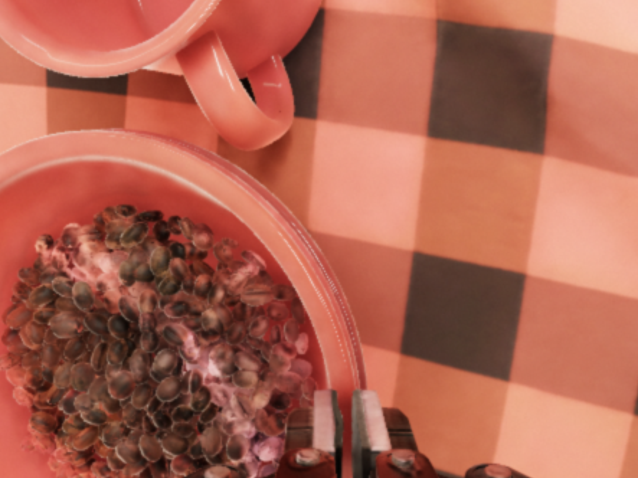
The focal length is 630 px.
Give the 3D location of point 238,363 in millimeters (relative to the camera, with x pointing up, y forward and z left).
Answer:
(-43, 215, 28)

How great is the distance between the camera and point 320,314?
167 mm

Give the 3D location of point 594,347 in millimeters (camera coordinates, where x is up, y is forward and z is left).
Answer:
(-37, 214, -93)

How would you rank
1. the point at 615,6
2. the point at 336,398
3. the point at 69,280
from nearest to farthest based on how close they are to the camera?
the point at 336,398
the point at 615,6
the point at 69,280

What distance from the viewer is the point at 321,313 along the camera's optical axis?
167mm

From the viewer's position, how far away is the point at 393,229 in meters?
0.23

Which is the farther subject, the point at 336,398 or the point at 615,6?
the point at 615,6

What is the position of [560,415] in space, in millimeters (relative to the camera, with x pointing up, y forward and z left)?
(-62, 220, -85)

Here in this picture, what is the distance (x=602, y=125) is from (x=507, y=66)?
3.5 cm

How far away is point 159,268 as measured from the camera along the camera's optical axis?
223 mm

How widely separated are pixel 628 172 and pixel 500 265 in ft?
0.17

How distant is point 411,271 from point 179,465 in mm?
106

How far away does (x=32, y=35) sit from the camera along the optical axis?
170mm

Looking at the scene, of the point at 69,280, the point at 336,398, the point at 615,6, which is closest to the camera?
the point at 336,398

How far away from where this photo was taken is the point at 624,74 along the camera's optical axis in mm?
192

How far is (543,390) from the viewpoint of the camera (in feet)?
0.72

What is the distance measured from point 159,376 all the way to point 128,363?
0.01m

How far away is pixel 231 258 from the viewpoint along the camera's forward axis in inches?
8.86

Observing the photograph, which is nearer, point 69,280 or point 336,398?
point 336,398

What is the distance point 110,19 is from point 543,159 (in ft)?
0.52

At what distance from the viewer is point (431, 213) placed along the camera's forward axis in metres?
0.22

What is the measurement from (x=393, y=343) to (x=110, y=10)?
0.521 feet
